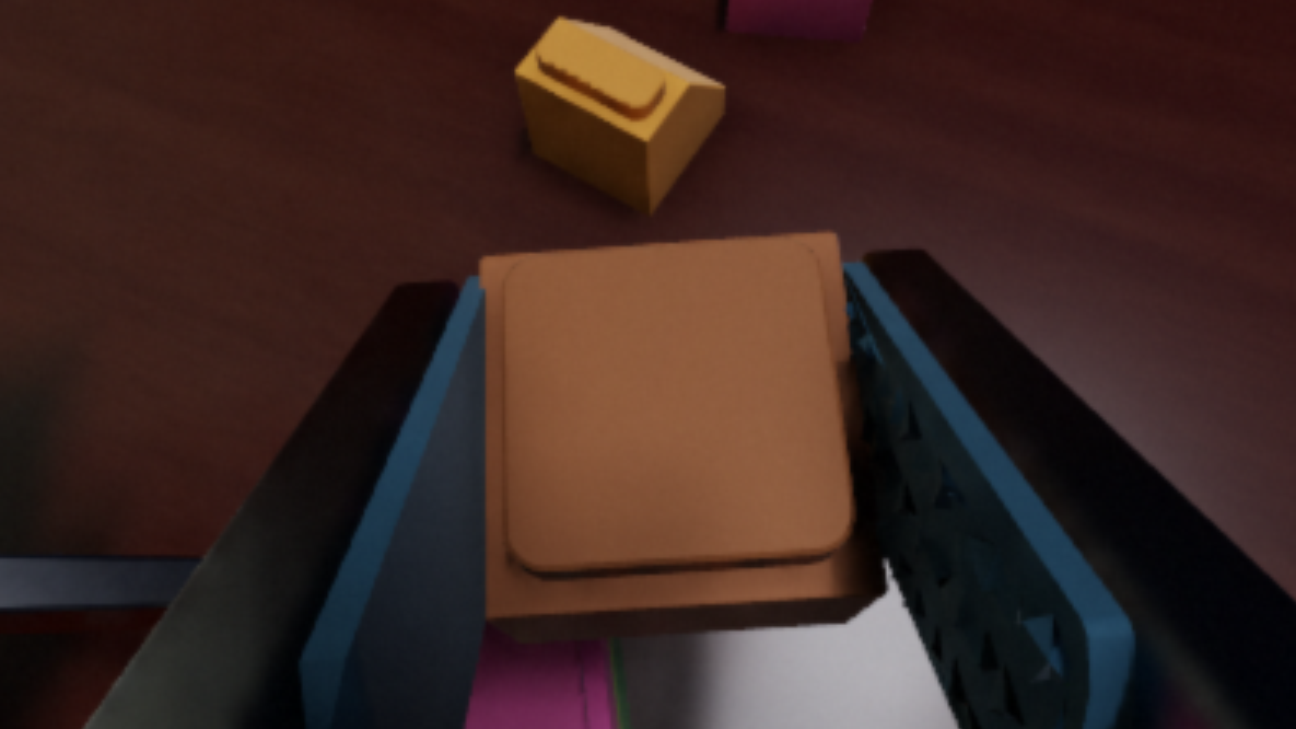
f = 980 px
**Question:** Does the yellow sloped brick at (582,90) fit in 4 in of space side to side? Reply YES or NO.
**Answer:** YES

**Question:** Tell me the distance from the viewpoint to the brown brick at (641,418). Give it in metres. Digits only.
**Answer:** 0.076

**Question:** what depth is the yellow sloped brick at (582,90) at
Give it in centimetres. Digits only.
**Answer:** 19.3

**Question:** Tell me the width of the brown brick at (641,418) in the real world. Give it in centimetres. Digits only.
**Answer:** 3.1

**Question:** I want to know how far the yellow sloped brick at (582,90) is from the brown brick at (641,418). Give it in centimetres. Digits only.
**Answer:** 13.1

